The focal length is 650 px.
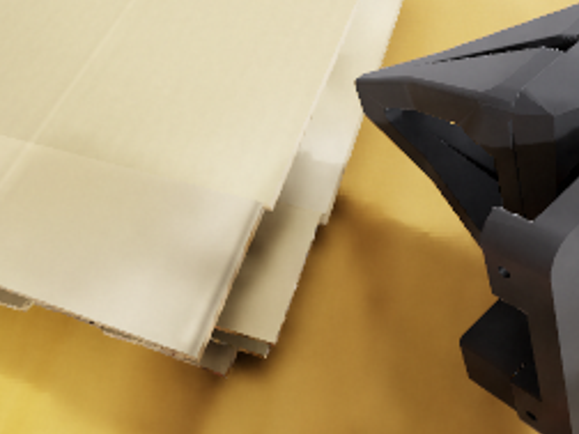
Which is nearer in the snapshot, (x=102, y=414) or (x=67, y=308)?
(x=67, y=308)

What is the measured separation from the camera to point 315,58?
0.23 m

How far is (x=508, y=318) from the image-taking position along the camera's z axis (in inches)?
6.15

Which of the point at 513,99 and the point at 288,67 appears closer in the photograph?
the point at 513,99

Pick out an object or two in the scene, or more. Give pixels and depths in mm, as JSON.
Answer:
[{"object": "cardboard box", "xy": [207, 28], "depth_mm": 239}]

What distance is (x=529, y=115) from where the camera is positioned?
5.23 inches

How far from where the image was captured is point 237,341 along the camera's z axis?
203 mm

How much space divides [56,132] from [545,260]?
0.17m

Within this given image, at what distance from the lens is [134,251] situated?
188mm

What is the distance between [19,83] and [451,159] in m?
0.16

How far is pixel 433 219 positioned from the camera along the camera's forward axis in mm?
234

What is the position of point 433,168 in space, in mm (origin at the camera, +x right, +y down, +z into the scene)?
(41, -15, 194)

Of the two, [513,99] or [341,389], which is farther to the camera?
[341,389]

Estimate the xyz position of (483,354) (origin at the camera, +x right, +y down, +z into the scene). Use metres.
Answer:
(0.042, 0.029, 0.152)

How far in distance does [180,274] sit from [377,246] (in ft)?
0.25

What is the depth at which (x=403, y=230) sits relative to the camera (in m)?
0.23

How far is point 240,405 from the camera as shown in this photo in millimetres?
204

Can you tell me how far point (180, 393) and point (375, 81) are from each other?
0.372 ft
